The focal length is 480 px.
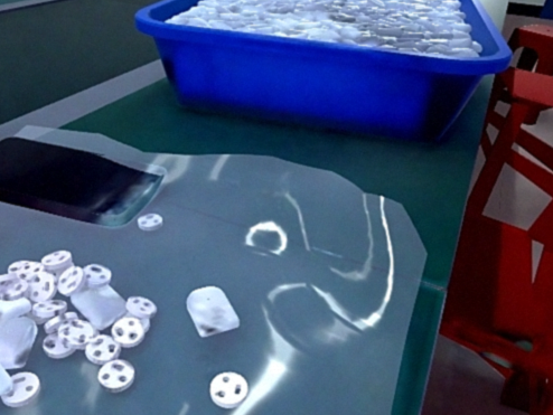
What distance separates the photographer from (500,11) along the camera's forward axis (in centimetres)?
119.8

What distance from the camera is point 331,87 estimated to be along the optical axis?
0.490 metres

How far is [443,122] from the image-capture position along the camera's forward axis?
495 mm

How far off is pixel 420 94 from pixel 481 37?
0.142 metres

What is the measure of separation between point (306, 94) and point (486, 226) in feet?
2.152

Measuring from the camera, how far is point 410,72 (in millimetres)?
459

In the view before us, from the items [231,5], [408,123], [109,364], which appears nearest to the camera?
[109,364]

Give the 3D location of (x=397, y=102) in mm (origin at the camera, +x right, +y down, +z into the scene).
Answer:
(118, -103, 485)

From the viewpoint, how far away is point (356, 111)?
0.503 m

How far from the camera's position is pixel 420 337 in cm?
28.4

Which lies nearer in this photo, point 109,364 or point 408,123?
point 109,364

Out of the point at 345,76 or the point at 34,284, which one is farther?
the point at 345,76

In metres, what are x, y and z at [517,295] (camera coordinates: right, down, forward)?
(0.410, 0.152, 0.842)

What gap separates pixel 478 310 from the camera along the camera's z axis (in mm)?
795

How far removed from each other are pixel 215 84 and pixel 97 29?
0.457 metres

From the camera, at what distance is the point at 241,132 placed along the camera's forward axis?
509 millimetres

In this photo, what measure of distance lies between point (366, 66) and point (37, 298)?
0.350 meters
